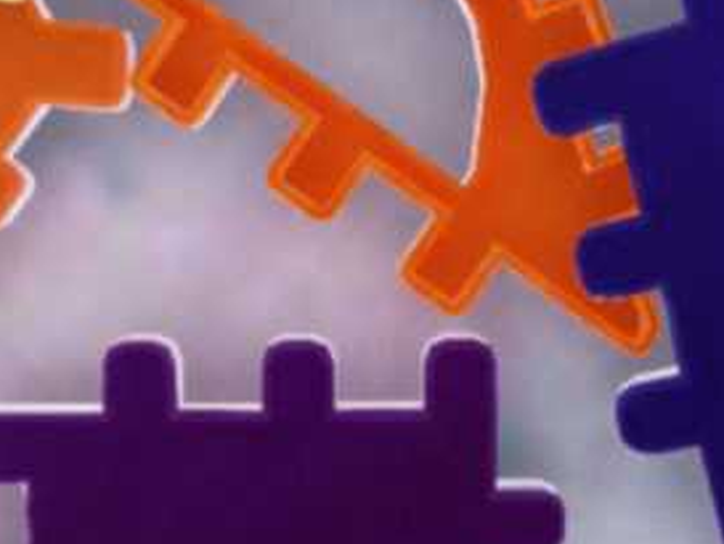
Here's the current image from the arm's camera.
Operator: depth from camera for point (494, 529)
Robot: 119 millimetres.
Operator: Can you tell how far point (210, 51) is from the camera?
Robot: 120 millimetres.
Operator: Point (494, 415) is how far from the camera?
Robot: 119 millimetres.
Operator: Let me check the distance from point (491, 542) to point (494, 415).
Robot: 11 millimetres.
